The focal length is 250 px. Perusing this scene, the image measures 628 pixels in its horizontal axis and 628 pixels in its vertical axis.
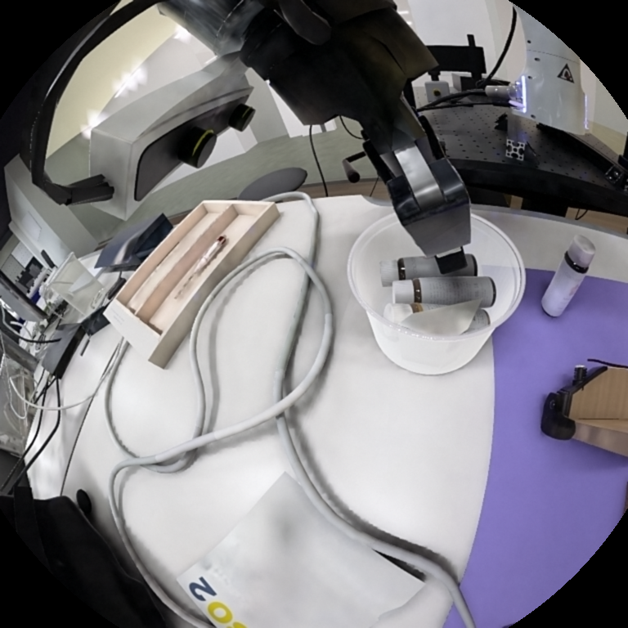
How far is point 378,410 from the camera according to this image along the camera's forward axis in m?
0.173

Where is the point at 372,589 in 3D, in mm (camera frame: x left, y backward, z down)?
(-37, -89, 174)

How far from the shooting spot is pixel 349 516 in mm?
133

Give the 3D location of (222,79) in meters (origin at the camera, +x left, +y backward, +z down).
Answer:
(0.043, -0.079, -0.111)

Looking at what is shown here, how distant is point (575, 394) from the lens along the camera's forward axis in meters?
0.094

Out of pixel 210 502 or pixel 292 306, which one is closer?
pixel 210 502

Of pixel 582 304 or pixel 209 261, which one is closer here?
pixel 582 304

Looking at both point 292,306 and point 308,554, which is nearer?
point 308,554

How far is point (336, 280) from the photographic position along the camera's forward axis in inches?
10.20

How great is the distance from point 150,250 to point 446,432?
61.7 cm

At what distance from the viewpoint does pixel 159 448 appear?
0.669ft

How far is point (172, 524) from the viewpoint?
15.1 centimetres

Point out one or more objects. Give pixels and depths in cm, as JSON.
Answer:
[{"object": "monitor", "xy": [34, 313], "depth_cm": 35.2}, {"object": "white cable", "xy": [329, 512], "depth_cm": 12.3}, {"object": "dark blue case", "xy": [108, 255], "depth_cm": 52.0}]

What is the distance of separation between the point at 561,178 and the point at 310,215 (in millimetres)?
412

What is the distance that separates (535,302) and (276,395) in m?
0.241

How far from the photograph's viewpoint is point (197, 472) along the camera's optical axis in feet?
0.591

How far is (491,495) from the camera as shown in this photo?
0.108 m

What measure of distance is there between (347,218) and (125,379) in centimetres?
37.9
